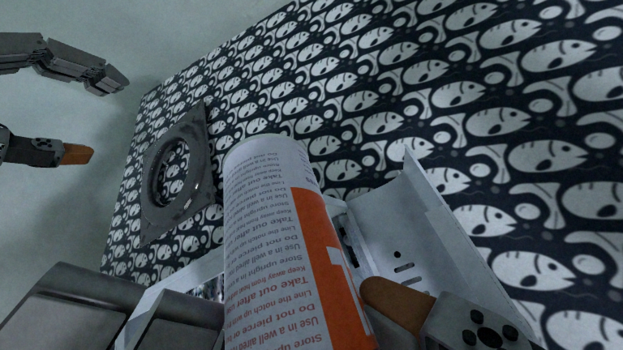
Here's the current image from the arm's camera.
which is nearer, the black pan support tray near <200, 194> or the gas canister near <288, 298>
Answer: The gas canister
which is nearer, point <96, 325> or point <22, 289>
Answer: Point <96, 325>
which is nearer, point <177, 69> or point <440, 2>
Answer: Point <440, 2>
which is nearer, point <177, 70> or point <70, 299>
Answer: Point <70, 299>
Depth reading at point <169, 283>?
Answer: 23 centimetres
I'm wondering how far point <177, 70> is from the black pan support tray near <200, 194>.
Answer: 45 centimetres
